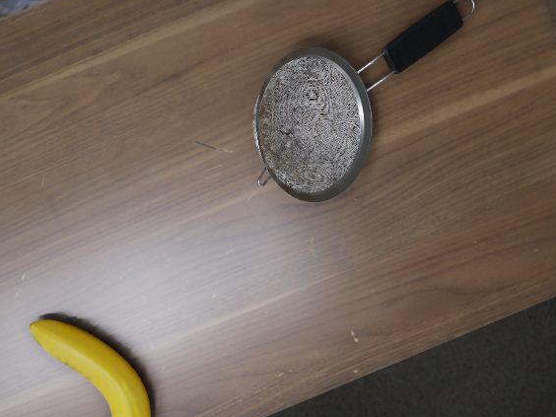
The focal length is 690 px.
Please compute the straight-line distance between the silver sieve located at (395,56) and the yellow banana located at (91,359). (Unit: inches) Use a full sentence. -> In the real scene, the silver sieve located at (395,56) and the yellow banana located at (91,359) are separated by 16.1 inches, point to point.
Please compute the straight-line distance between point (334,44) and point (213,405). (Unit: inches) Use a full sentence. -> In the real scene, point (334,44) and point (213,405) are separated by 15.1 inches, point to point.
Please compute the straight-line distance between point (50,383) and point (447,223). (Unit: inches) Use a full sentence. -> In the real scene, point (50,383) and point (447,223) are separated by 16.9 inches, point to point.
